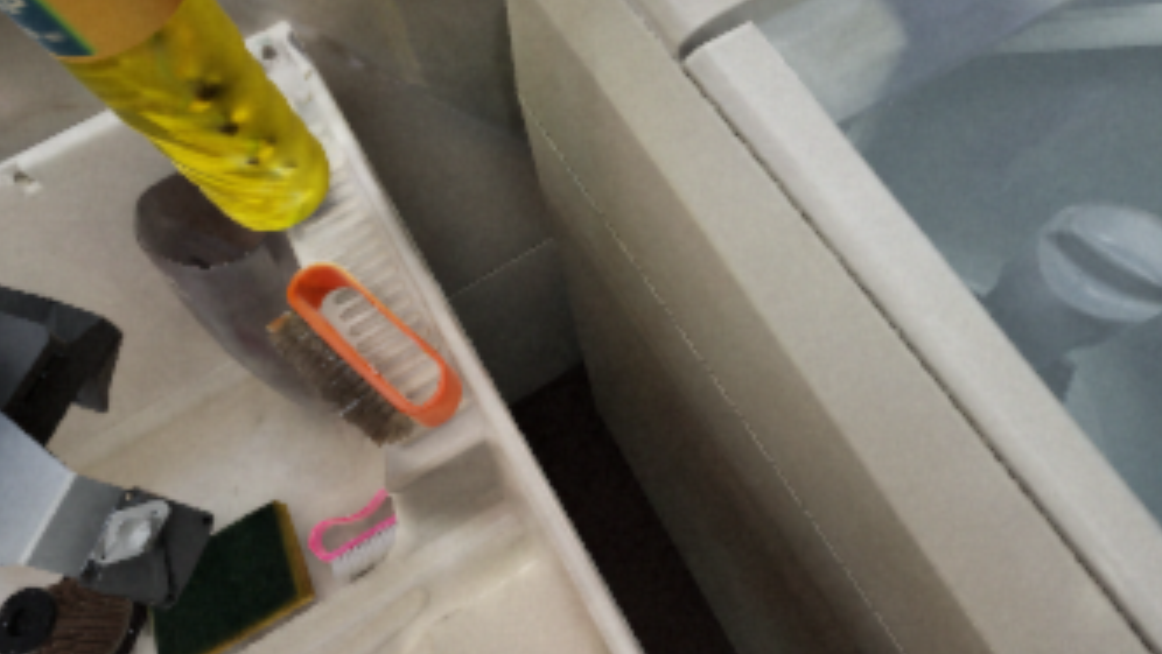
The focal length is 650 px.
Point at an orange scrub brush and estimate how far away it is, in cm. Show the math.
Location: (327, 347)
Edge pixels: (287, 293), (437, 426)
Apparent size = sqrt((437 - 287)^2 + (426 - 293)^2) = 200 px
Actual size ≈ 9.5 cm
Depth = focal length * actual size / apparent size = 650 * 9.5 / 200 = 30.9 cm
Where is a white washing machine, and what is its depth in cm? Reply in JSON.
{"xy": [852, 473], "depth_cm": 24.5}
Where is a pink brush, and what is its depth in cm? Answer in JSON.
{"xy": [376, 543], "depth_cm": 50.4}
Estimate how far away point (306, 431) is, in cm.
57.6
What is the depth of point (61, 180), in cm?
40.7
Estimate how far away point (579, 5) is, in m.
0.314
